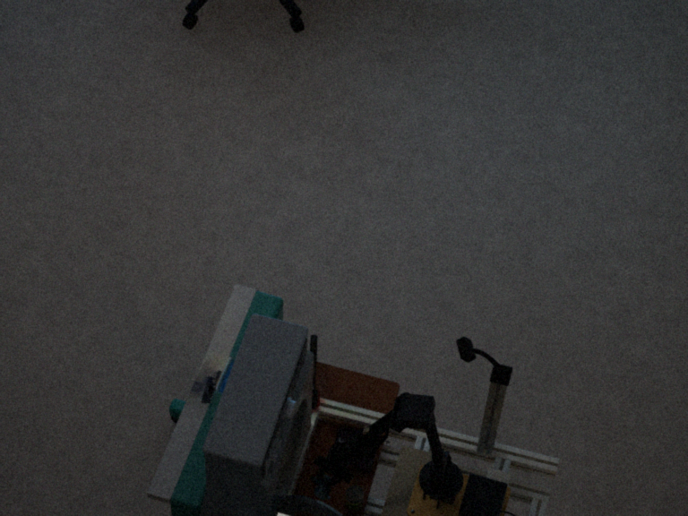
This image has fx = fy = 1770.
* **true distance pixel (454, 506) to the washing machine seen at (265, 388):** 0.59 m
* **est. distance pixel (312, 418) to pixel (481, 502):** 0.49 m
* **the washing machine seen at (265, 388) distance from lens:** 3.87 m
